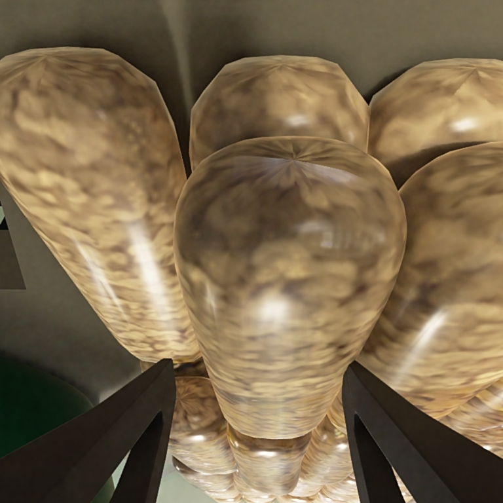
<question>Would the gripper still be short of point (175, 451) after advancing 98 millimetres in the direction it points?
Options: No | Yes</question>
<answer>No</answer>
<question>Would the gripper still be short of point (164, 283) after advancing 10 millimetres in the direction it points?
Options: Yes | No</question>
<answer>Yes</answer>
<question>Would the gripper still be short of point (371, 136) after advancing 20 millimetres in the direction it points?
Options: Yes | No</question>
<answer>No</answer>
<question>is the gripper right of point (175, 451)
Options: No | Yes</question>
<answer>Yes</answer>
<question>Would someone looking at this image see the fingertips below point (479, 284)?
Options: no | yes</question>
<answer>yes</answer>
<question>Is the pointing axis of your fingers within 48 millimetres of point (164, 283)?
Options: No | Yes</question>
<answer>Yes</answer>
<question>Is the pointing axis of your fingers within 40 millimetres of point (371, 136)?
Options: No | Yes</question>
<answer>No</answer>
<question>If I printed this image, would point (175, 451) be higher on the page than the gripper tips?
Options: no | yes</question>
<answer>no</answer>
